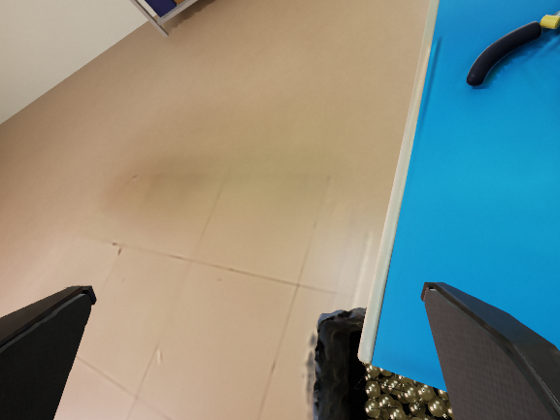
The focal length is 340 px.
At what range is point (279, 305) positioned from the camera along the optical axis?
3.678 feet

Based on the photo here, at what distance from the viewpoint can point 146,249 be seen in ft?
5.258

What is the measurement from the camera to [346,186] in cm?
117.8

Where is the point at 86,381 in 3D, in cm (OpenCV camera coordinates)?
(-79.4, 70.6, 143.1)

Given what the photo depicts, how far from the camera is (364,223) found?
1085 millimetres

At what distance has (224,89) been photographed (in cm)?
184.8

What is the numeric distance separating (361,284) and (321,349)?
0.374m

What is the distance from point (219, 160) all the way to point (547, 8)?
4.694ft

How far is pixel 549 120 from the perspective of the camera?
230 mm

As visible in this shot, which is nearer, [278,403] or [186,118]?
[278,403]

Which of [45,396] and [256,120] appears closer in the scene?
[45,396]

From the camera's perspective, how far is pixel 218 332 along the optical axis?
1.198 m

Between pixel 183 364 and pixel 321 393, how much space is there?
73.7cm

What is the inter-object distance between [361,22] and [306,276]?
116.6cm

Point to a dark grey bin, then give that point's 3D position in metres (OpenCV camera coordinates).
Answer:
[335, 397], at (0.111, 0.373, 0.687)

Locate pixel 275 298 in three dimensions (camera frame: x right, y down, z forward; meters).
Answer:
(-0.015, 0.292, 1.139)

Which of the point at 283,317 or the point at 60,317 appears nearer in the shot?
the point at 60,317

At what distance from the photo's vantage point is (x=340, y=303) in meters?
1.018
